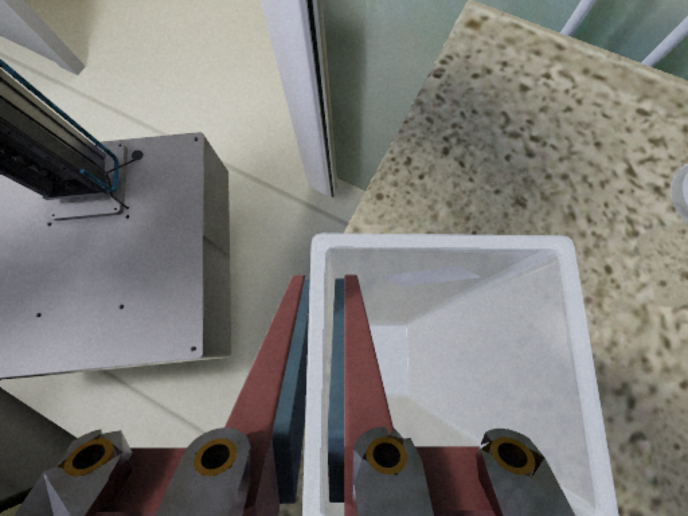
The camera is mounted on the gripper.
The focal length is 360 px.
[request] Tell me if the spot at <132, 26> is beyond 62 cm from the camera. (Y/N)
[reply] Y.
[request] Tell me if the spot at <284, 481> is beyond 4 cm from the camera. (Y/N)
[reply] Y.
[request] Tell me if the spot at <261, 116> is beyond 60 cm from the camera. (Y/N)
[reply] Y.
[request] Tell me if the spot at <65, 266> is beyond 45 cm from the camera. (Y/N)
[reply] Y.
[request] Tell me if the spot at <23, 219> is beyond 40 cm from the camera. (Y/N)
[reply] Y.
[request] Tell me if the spot at <634, 206> is beyond 70 cm from the camera. (Y/N)
[reply] N.
[request] Need depth of the spot at <292, 469> from the camera. Give it in centimeters.
[reply] 6.6 cm.
[request] Now find how far the spot at <261, 116> is from the spot at <132, 26>. Give it in centimeters.
[reply] 72.3 cm.
